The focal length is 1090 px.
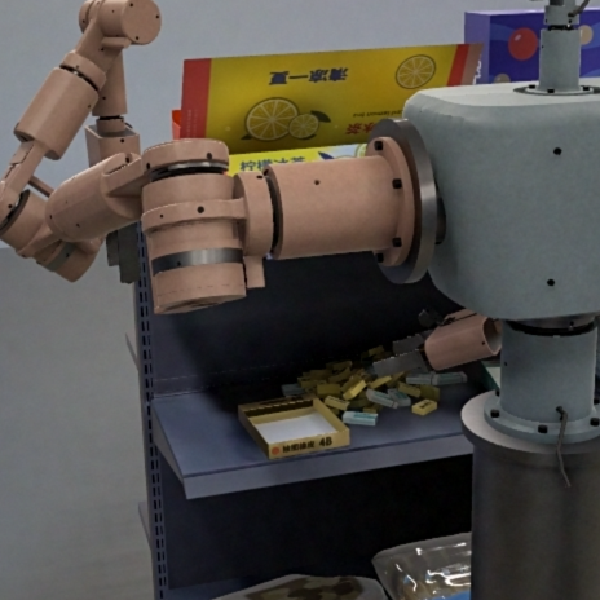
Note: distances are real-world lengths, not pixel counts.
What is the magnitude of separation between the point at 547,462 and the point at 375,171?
14.00 inches

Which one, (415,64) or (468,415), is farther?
(415,64)

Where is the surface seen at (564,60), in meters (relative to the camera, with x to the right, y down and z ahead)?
(0.263, -0.239, 1.087)

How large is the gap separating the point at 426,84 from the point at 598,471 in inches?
31.93

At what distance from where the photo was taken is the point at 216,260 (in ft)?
3.291

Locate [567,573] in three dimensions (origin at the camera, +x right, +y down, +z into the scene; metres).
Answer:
(0.288, 0.295, 1.197)

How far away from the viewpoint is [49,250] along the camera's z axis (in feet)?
4.272

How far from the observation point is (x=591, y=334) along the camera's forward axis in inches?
45.65

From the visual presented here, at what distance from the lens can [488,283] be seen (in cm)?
106.9

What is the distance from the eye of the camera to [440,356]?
62.85 inches

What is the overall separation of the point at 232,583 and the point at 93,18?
1.061m

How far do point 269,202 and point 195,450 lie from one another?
694 millimetres

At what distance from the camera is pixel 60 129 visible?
4.242ft

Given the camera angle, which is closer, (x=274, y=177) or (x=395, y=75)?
(x=274, y=177)

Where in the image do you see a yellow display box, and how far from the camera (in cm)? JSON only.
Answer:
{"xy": [274, 422], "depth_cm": 171.2}

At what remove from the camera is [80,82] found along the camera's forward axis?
51.24 inches

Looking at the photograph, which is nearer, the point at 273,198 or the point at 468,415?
the point at 273,198

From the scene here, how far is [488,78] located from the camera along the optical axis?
1816mm
